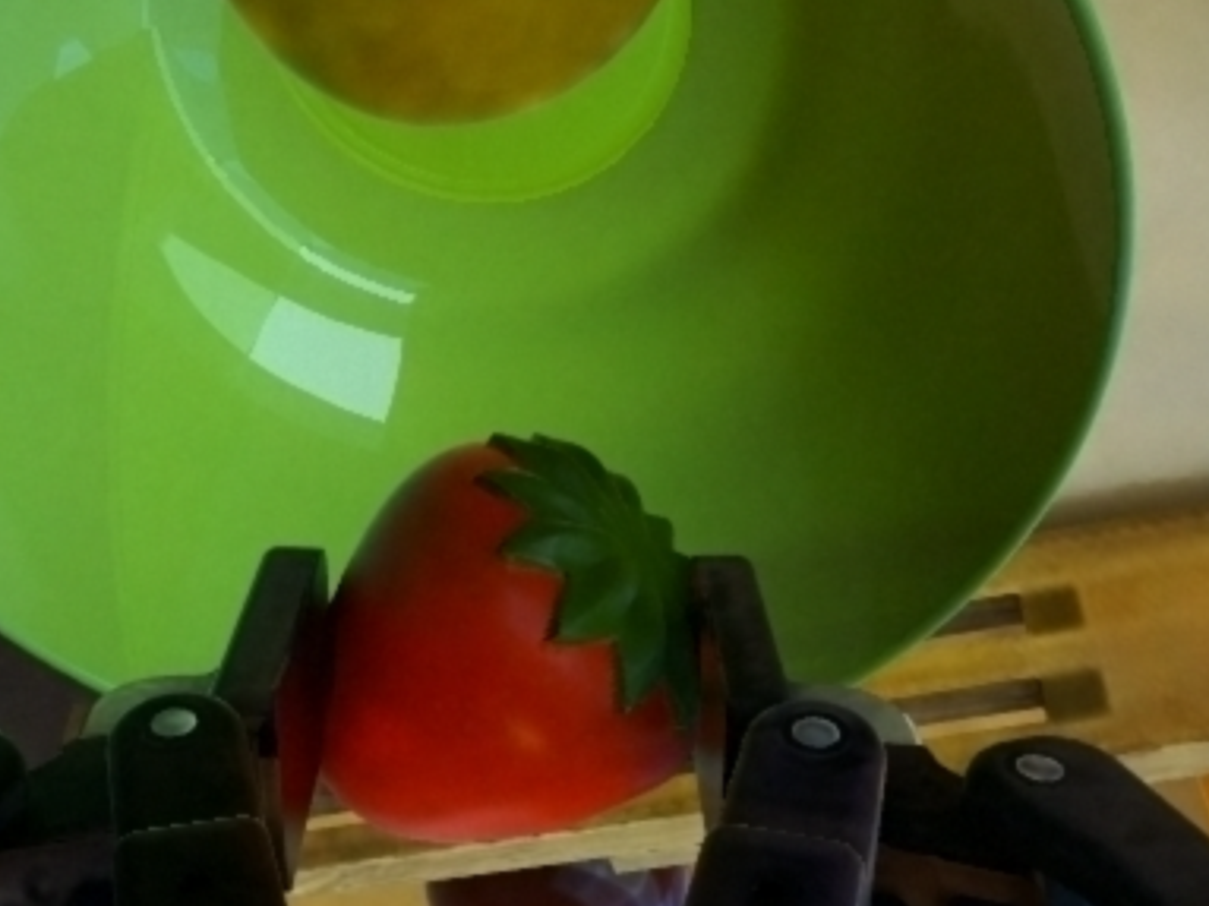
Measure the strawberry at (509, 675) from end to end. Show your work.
Real size ≈ 4.4 cm
Endpoints: (509, 436), (509, 839)
Size in pixels = 839 - 436 = 403 px
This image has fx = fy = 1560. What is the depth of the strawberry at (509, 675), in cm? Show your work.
Distance from the camera = focal length * real size / size in pixels = 1560 * 4.4 / 403 = 17.0 cm
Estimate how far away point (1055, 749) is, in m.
0.135
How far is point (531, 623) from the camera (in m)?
0.156
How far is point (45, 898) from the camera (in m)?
0.134
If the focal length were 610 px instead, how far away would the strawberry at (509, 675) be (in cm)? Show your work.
Distance from the camera = focal length * real size / size in pixels = 610 * 4.4 / 403 = 6.7 cm
